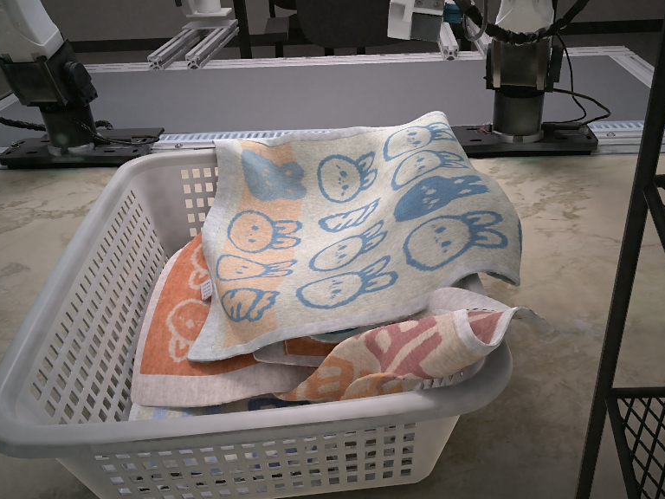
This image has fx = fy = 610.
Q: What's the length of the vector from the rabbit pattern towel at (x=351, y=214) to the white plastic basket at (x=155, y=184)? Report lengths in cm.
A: roughly 18.6 centimetres
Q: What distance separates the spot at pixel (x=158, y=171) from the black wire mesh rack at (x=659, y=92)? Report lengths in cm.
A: roughly 48.5 centimetres
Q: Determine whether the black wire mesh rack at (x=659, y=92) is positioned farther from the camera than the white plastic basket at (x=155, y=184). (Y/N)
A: N
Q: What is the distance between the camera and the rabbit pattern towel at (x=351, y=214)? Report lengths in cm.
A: roughly 52.1 centimetres
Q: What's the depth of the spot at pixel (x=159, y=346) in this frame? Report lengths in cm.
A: roughly 44.4 centimetres
